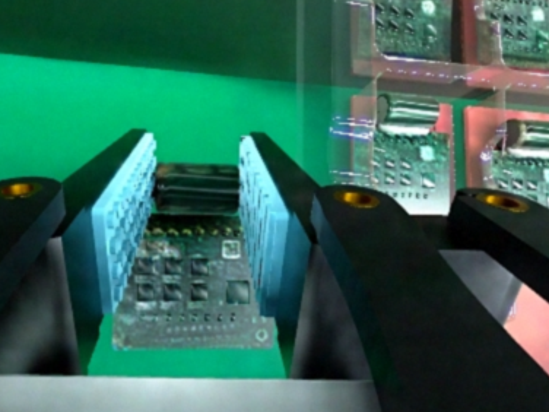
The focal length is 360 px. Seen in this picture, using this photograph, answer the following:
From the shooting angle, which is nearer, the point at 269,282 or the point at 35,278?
the point at 35,278

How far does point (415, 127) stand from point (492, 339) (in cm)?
18.1

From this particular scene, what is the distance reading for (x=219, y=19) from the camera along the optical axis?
18.8cm

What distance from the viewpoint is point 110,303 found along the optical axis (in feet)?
0.205

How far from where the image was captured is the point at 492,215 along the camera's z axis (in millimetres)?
52

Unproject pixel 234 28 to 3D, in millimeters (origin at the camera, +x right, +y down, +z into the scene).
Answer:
(-23, -92, 190)

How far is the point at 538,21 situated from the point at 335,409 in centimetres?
27.5

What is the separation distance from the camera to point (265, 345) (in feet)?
0.391

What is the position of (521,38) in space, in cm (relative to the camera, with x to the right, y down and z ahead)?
(13.1, -9.1, 23.0)

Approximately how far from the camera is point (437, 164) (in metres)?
0.204

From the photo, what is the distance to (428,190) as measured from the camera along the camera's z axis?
0.201 metres

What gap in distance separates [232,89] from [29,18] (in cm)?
10.3

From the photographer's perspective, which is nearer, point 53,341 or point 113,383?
point 113,383

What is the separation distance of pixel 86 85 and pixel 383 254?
169mm

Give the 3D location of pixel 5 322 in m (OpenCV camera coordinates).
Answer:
(-0.038, 0.016, 0.045)

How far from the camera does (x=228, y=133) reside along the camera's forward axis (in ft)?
0.592

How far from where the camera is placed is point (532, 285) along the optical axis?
0.044m

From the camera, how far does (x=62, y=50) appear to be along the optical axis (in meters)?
0.160

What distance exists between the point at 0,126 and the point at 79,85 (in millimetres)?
40

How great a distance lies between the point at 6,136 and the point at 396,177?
187 millimetres
